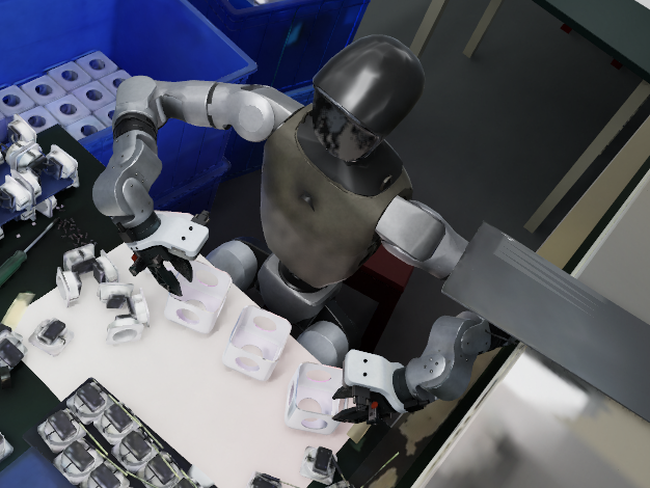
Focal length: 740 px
[INFO] deeper object, the square block near (100, 70) vs the white housing near (171, 310): the square block
[INFO] viewer distance to point (86, 436): 1.029 metres
[INFO] the long grey panel near (597, 322) range from camera: 0.861 metres
[INFO] distance the white grey component near (69, 465) to the square block near (100, 70): 1.207 metres
[INFO] sensor-to-white grey component near (69, 465) distance: 0.982 metres
[INFO] depth of point (298, 444): 1.114 metres
[INFO] point (646, 231) camera range: 0.991 metres
